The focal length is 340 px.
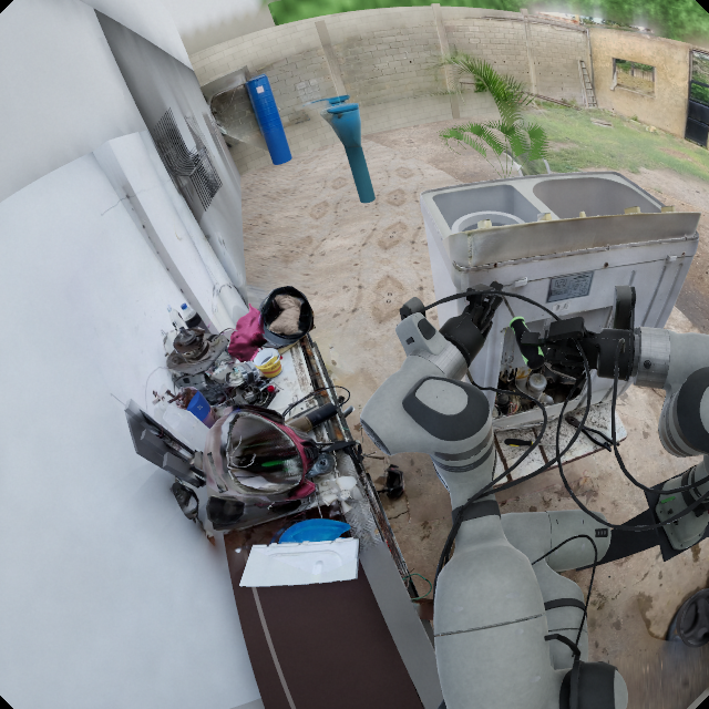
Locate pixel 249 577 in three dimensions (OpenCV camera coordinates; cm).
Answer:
(-33.0, 70.4, 87.3)

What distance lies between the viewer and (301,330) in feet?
4.715

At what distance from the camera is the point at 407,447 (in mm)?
424

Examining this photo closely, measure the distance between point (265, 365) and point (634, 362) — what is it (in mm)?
1322

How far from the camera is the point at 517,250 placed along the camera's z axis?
572 millimetres

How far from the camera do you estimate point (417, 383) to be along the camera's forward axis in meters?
0.438

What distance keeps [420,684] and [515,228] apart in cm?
114.7

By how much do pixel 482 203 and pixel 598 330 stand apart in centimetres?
48.1

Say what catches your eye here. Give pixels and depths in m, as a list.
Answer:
- motor assembly (203,349): 1.315 m
- white lid (270,561): 0.900 m
- black round container (306,321): 1.455 m
- bag (279,461): 0.999 m

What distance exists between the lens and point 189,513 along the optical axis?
3.295ft

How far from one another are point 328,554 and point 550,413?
856 mm

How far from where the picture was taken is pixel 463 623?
8.35 inches

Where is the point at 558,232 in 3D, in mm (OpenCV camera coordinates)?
(387, -232, 532)

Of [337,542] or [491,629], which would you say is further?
[337,542]

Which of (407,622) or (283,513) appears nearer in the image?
(407,622)

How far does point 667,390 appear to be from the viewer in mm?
336

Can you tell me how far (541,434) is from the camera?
39.9 centimetres

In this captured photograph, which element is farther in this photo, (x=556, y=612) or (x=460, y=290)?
(x=460, y=290)
